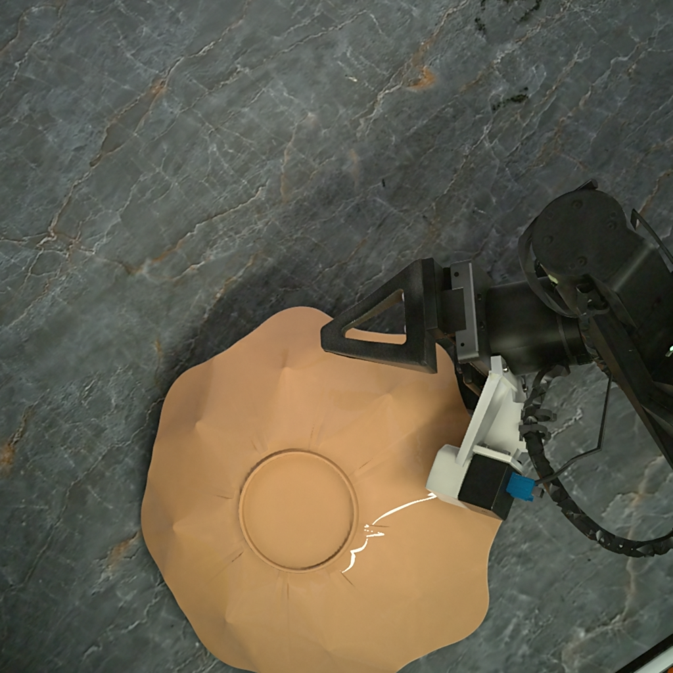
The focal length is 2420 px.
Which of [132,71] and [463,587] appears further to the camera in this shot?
[132,71]

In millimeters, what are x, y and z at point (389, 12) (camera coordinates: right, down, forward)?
(36, -222, 1657)

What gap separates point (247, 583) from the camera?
1.52 metres

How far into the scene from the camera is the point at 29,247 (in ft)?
5.37

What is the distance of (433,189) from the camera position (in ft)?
5.37

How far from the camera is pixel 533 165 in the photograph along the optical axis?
5.372ft

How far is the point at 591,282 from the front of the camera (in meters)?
1.38

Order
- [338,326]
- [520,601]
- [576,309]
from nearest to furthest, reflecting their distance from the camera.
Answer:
[576,309] < [338,326] < [520,601]

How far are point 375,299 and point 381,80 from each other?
0.765 ft

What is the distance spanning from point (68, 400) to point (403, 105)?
30.2 cm

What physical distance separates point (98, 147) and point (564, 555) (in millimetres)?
418

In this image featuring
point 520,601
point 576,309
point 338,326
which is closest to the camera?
point 576,309

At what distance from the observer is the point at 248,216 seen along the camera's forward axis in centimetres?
163.6

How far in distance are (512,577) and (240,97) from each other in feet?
1.23

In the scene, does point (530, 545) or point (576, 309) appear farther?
point (530, 545)

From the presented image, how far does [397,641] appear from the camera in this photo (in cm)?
152.4

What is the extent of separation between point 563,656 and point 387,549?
0.541 ft

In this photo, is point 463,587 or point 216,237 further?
point 216,237

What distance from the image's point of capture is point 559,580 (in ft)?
5.22

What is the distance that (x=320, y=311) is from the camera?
5.112ft

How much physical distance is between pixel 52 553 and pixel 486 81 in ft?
1.42

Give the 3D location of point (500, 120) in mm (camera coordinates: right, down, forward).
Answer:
(111, -147, 1643)

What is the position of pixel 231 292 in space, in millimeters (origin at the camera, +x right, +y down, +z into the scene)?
(-71, -30, 1627)
